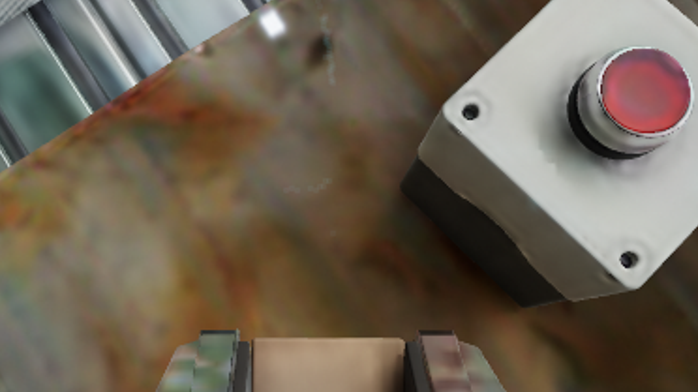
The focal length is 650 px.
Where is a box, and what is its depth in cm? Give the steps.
Pixel: (659, 134)
Edge pixels: (494, 56), (686, 236)
Size in the image = √((686 − 494)² + (236 − 56)²) = 263 px
Actual size ≈ 7.2 cm
Distance = focal length × actual size / size in the image = 650 × 7.2 / 263 = 17.8 cm
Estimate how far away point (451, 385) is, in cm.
7.5
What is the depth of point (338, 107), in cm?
27.2
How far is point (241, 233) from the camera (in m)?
0.263
